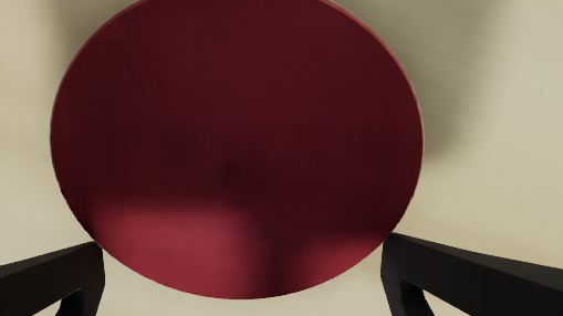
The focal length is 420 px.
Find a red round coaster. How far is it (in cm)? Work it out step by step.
Location: (184, 130)
Edges: (48, 138), (424, 138)
Size in pixels = 424 - 48 = 376 px
Actual size ≈ 8.8 cm
Distance = focal length · actual size / size in pixels = 420 · 8.8 / 376 = 9.8 cm
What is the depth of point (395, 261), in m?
0.107
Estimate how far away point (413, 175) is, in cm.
10.2
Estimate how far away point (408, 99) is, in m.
0.092
